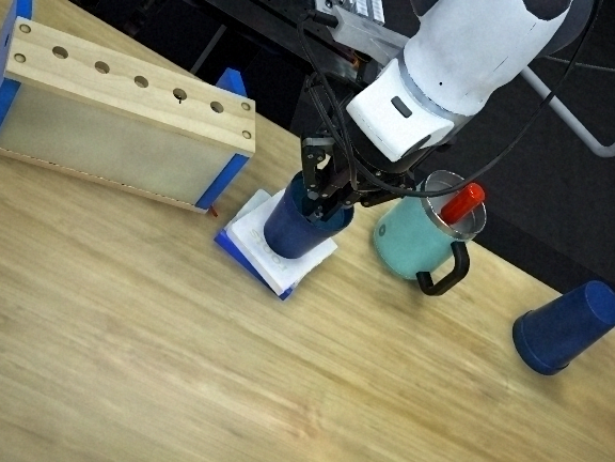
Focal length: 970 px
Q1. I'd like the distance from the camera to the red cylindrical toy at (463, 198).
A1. Roughly 1.089 m

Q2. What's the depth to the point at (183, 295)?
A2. Roughly 0.989 m

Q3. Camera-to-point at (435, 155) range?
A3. Roughly 2.650 m

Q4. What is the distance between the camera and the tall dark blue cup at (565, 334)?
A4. Roughly 1.152 m

